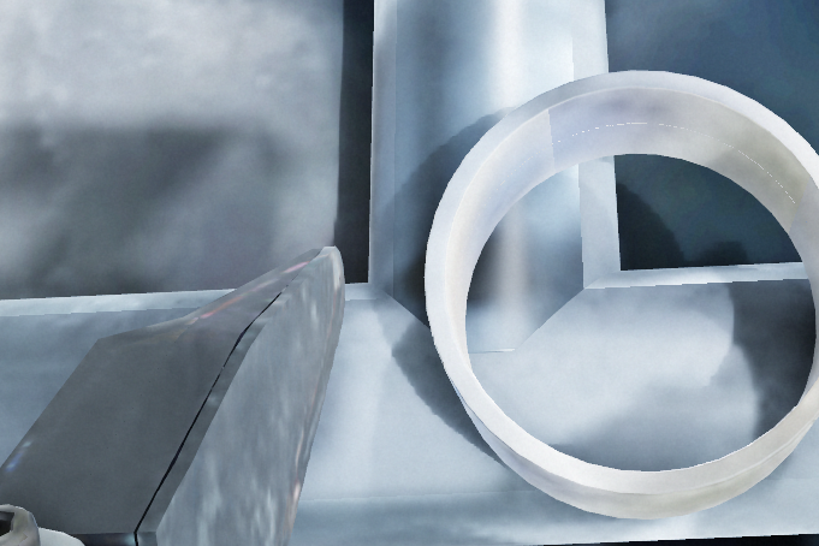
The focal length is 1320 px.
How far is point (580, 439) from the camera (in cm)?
14.5
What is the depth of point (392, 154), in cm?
16.4
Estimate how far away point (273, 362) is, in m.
0.106
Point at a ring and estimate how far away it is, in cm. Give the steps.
Location: (524, 155)
Edges: (508, 465), (772, 113)
Apparent size = sqrt((772 - 508)^2 + (465 - 113)^2) = 440 px
Physical size: about 4.5 cm
Distance = focal length * physical size / apparent size = 1320 * 4.5 / 440 = 13.5 cm
